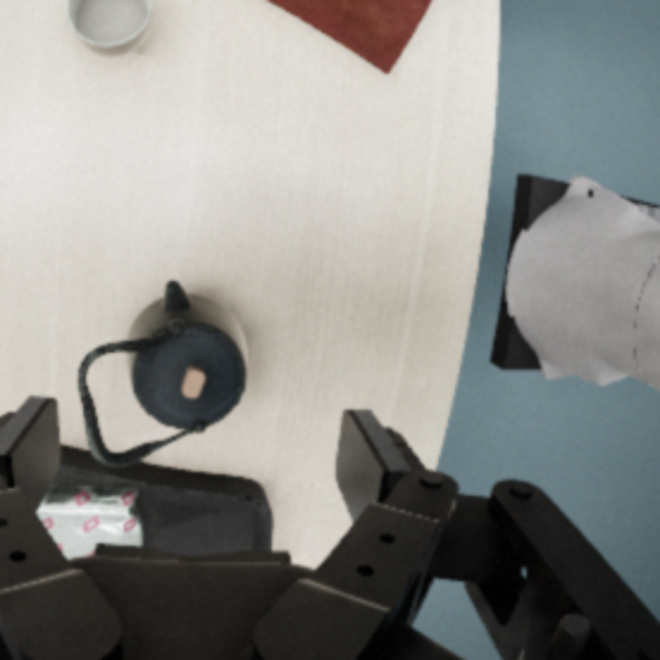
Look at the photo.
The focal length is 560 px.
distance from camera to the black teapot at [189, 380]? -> around 35.0 cm
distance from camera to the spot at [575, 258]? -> around 40.9 cm
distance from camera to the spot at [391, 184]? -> around 43.5 cm
